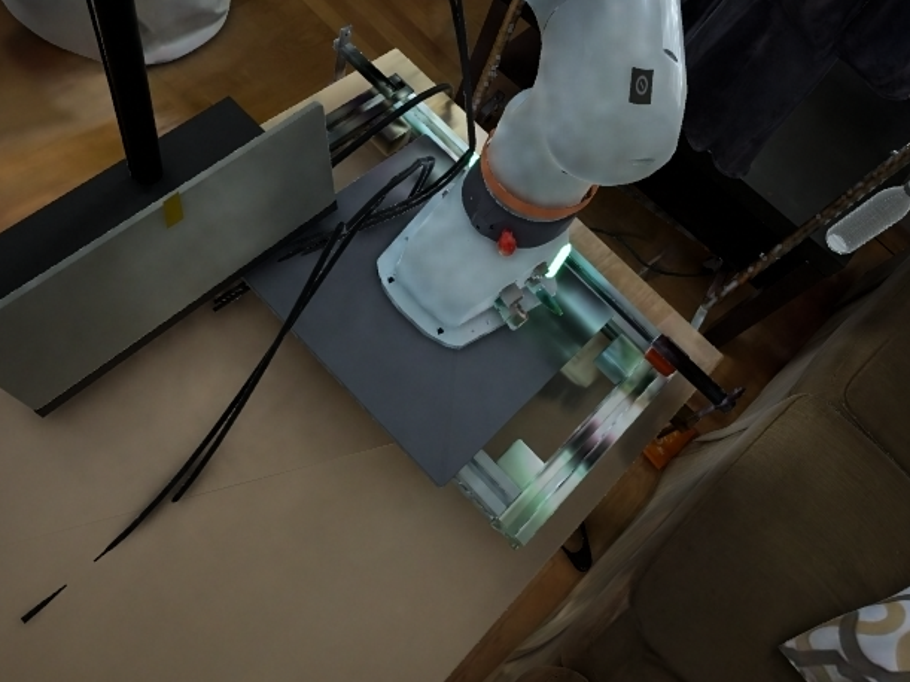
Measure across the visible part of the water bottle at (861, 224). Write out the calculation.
Real span ≈ 17.5 cm
Opposite edges: (831, 247), (906, 193)
Span in the image = √((906 − 831)² + (247 − 193)²) = 92 px
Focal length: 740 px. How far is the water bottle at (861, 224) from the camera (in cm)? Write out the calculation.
Depth = focal length × real span / span in the image = 740 × 17.5 / 92 = 140.8 cm
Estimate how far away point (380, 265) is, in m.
0.829
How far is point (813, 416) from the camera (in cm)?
126.8
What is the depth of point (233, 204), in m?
0.687
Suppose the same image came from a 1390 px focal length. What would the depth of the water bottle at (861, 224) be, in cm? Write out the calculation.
Depth = focal length × real span / span in the image = 1390 × 17.5 / 92 = 264.4 cm
